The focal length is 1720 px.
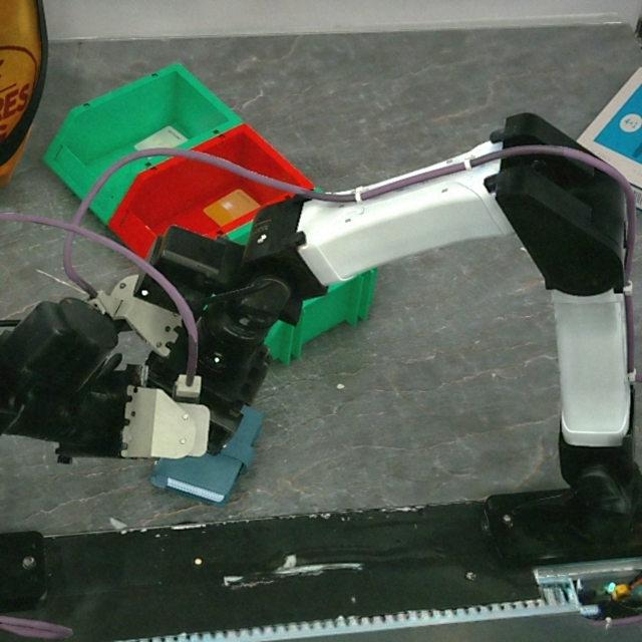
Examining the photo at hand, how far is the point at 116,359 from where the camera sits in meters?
1.434

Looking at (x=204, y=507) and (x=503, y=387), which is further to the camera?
(x=503, y=387)

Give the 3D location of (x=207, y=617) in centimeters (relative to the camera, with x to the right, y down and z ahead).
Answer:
(-10.1, 26.3, 152.4)

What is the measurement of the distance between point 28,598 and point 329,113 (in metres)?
0.739

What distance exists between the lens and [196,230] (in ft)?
6.041

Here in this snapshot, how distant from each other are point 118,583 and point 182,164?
480 millimetres

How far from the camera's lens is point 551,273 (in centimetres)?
132.1

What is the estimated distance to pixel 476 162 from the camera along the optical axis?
130.7 cm

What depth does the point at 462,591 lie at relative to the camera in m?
1.565

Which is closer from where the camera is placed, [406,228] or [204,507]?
[406,228]

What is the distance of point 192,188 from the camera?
6.041ft

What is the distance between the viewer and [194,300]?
141.9 cm

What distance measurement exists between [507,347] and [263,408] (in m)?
0.268

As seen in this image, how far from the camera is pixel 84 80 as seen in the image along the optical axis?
78.39 inches

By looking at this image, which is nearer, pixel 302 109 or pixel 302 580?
pixel 302 580

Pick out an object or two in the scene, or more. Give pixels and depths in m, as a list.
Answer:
- green bin (185, 109): 1.920 m

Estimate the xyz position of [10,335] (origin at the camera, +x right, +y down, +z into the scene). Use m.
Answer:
(-0.245, 0.011, 1.355)

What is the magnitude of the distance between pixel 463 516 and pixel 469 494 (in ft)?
0.095
